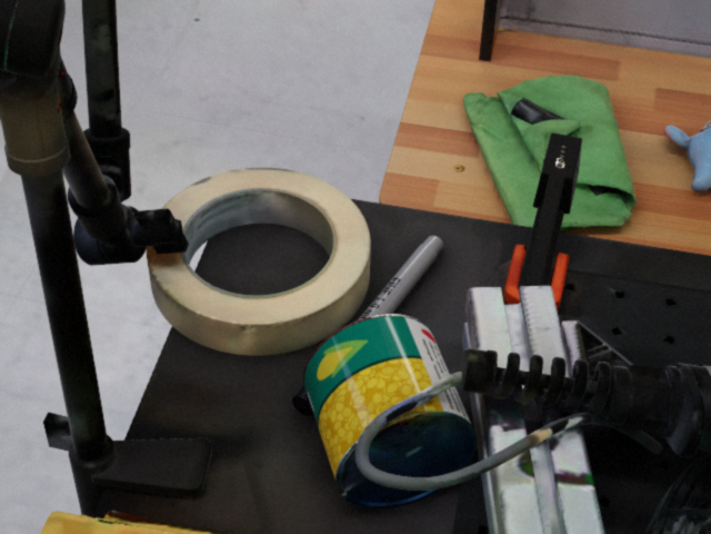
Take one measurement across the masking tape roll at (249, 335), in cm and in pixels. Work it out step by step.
Real size ≈ 11.2 cm
Edge pixels: (148, 261), (369, 261)
Size in pixels = 369 − 148 = 221 px
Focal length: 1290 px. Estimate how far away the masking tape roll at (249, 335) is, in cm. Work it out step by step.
Depth = focal length × real size ÷ size in pixels = 1290 × 11.2 ÷ 221 = 65.4 cm
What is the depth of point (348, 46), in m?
2.044
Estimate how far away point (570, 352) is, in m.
0.572
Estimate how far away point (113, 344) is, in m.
1.598
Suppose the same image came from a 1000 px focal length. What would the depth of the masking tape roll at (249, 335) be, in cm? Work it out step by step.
Depth = focal length × real size ÷ size in pixels = 1000 × 11.2 ÷ 221 = 50.7 cm
